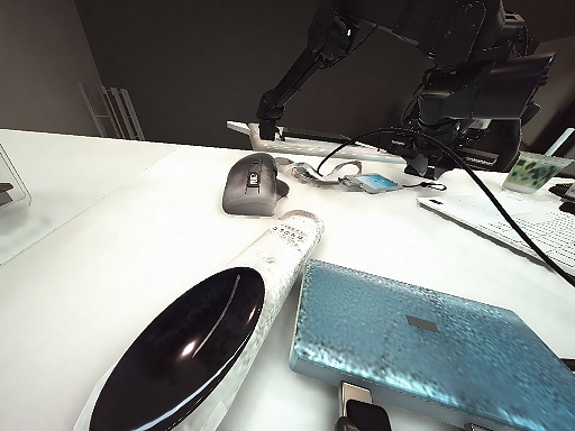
**Question:** Tell me how far into the scene the point at (102, 340) sits, measured from the camera.
**Answer:** Around 7.7 centimetres.

**Question:** Depth of the blue usb hub located at (345, 341) from the viewer?
**Answer:** Around 7.3 centimetres.

**Question:** How far into the scene is the black cable located at (489, 194), counting from the camera?
**Answer:** Around 15.0 centimetres.

**Question:** Let me know the depth of the grey lanyard located at (299, 170).
**Answer:** Around 32.6 centimetres.

**Question:** depth of the computer mouse located at (261, 173)
**Answer:** Around 19.0 centimetres.

**Question:** Measure how far the point at (512, 211) and the blue usb hub located at (345, 341) are from each other.
**Answer:** Around 40.8 centimetres.

